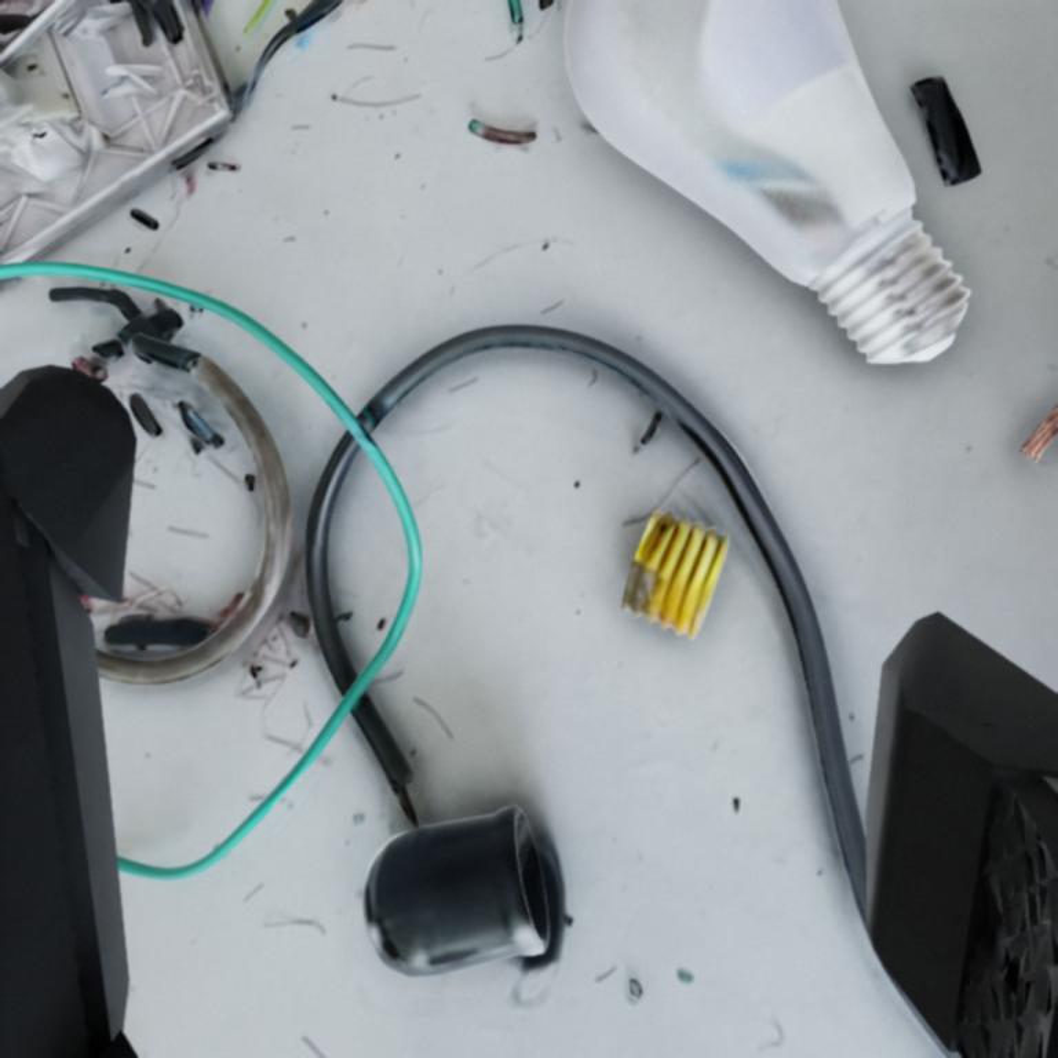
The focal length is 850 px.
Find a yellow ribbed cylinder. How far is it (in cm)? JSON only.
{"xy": [678, 566], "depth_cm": 19.7}
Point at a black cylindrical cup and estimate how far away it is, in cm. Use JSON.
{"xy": [492, 865], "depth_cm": 19.4}
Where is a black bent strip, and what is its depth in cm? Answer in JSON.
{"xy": [66, 294], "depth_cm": 27.0}
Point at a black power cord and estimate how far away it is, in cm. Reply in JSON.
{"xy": [841, 798], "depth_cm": 19.8}
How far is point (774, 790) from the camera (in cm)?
21.2
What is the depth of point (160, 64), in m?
0.266
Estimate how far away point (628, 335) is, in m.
0.231
